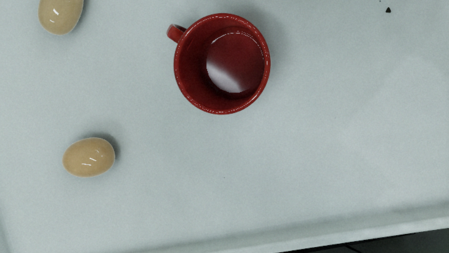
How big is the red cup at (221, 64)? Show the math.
True size: about 9.1 cm
Endpoints: (210, 14), (233, 112)
Size in the image = sqrt((233 - 210)^2 + (112 - 14)^2) = 101 px
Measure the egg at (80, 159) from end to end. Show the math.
True size: about 6.1 cm
Endpoints: (62, 164), (114, 151)
Size in the image = sqrt((114 - 62)^2 + (164 - 151)^2) = 54 px
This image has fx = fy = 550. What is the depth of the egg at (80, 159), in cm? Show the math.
Distance = focal length * true size / size in the image = 550 * 6.1 / 54 = 62.1 cm
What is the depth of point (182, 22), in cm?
58.7
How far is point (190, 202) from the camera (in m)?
0.638
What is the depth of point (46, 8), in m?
0.571
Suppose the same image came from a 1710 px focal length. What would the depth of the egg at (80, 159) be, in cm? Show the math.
Distance = focal length * true size / size in the image = 1710 * 6.1 / 54 = 193.2 cm
